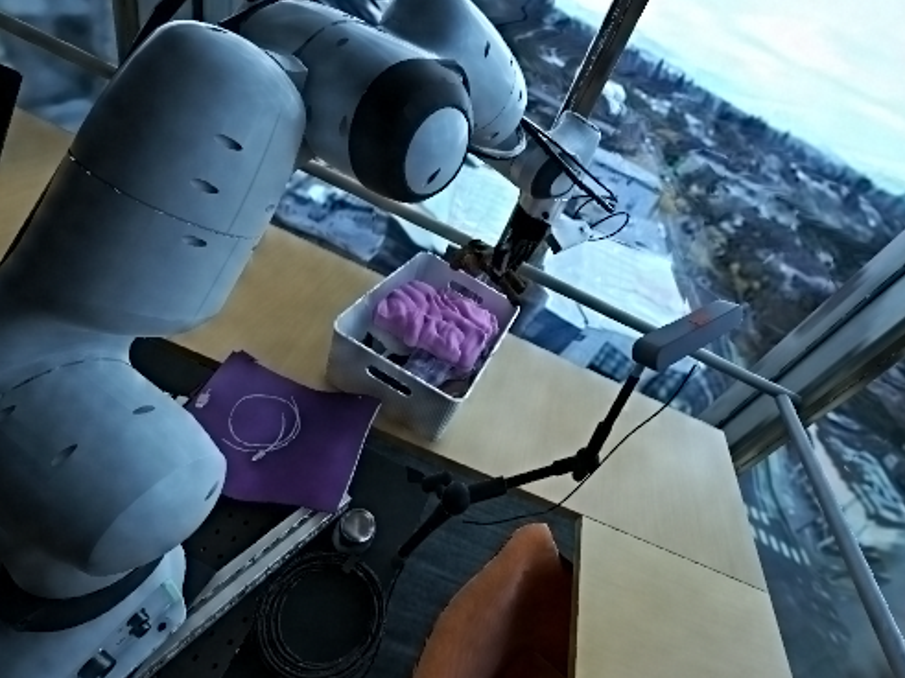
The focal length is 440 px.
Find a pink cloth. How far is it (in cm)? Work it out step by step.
Position in the image: (428, 308)
Edge pixels: (387, 296), (484, 344)
Apparent span = √((484 - 387)² + (344 - 296)²) = 108 px
Actual span ≈ 23.8 cm
Distance from the camera = focal length · actual span / apparent span = 440 · 23.8 / 108 = 97.0 cm
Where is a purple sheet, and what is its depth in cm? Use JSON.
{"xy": [310, 455], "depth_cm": 72.6}
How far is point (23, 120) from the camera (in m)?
1.101
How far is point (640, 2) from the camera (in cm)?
82.6
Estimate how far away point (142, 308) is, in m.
0.271
